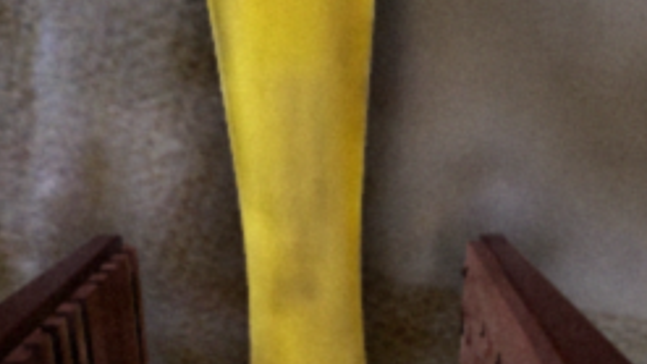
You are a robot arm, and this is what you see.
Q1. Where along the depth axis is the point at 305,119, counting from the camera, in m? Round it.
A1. 0.08m

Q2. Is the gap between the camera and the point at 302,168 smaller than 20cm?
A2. yep

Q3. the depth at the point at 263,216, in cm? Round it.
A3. 9cm

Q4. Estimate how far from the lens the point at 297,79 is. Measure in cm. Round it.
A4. 8cm

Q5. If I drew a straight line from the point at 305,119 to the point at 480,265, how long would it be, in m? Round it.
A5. 0.03m

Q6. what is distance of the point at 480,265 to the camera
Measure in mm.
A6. 87mm

